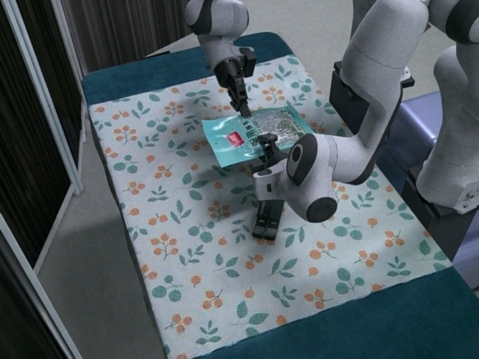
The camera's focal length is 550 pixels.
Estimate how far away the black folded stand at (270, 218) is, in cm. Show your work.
Real span ≈ 6.3 cm
Edges: (256, 215), (280, 221)
Span in the image = √((280 - 256)² + (221 - 215)²) = 25 px
Depth = focal length · real span / span in the image = 550 · 6.3 / 25 = 138.6 cm
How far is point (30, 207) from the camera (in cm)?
205.5
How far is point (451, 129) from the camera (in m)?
1.283
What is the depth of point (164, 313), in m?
1.259
